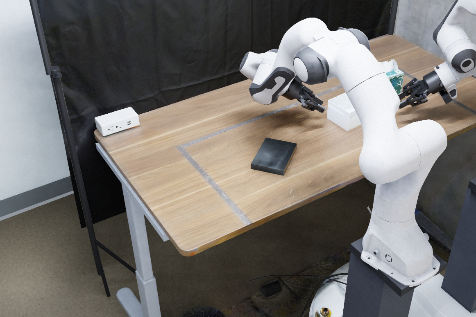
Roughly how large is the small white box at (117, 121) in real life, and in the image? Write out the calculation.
True size ≈ 15.4 cm
Edge pixels: (97, 128), (138, 115)
Apparent size = √((138 - 97)² + (128 - 115)²) = 43 px
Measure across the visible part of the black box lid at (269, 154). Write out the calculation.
True size ≈ 11.9 cm
Edge pixels: (257, 152), (291, 159)
Apparent size = √((291 - 257)² + (159 - 152)²) = 35 px
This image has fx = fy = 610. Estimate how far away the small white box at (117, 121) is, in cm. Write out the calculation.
Distance = focal length × true size / apparent size = 610 × 15.4 / 43 = 218.5 cm
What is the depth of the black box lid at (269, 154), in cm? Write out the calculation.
Distance = focal length × true size / apparent size = 610 × 11.9 / 35 = 207.4 cm
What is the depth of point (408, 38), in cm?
279.8
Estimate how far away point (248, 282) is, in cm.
276.2
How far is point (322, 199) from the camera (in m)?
3.220
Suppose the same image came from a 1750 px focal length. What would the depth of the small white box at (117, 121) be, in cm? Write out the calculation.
Distance = focal length × true size / apparent size = 1750 × 15.4 / 43 = 626.7 cm
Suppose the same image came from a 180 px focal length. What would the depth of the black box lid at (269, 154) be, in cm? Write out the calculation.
Distance = focal length × true size / apparent size = 180 × 11.9 / 35 = 61.2 cm
